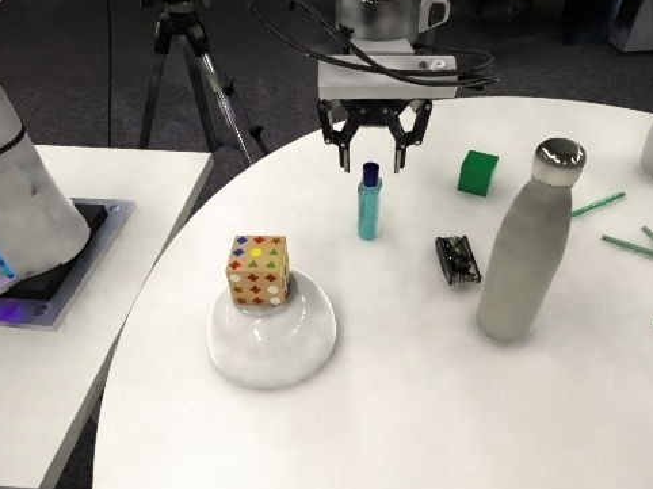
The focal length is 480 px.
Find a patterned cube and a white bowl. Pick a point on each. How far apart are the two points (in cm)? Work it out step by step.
Patterned cube: pixel (252, 271), depth ≈ 47.4 cm
White bowl: pixel (271, 347), depth ≈ 50.4 cm
Offset across the image ≈ 8.2 cm
Depth offset = 50.4 − 47.4 = 3.0 cm
Total distance = √(offset across the image² + depth offset²) = √(8.2² + 3.0²) = 8.7 cm
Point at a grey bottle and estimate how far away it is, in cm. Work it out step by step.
Position in the image: (522, 229)
Edge pixels: (491, 248), (557, 270)
Apparent size = √((557 − 491)² + (270 − 248)²) = 70 px
True size ≈ 6.9 cm
Distance = focal length × true size / apparent size = 480 × 6.9 / 70 = 47.3 cm
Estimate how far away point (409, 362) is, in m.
0.557
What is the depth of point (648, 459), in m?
0.477
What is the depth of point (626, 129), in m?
0.929
